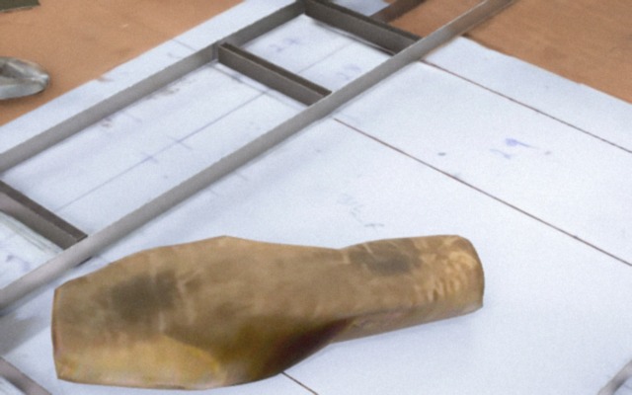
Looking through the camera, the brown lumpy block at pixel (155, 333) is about 442 millimeters away.
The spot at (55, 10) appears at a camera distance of 658 millimeters.
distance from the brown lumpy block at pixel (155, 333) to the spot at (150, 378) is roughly 15 millimeters
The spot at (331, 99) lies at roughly 590 millimeters from the camera.
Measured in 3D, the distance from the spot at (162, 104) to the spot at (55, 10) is 100 millimeters.
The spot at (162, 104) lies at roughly 594 millimeters from the camera.
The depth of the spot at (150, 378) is 443 millimeters.
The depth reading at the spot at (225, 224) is 526 millimeters.
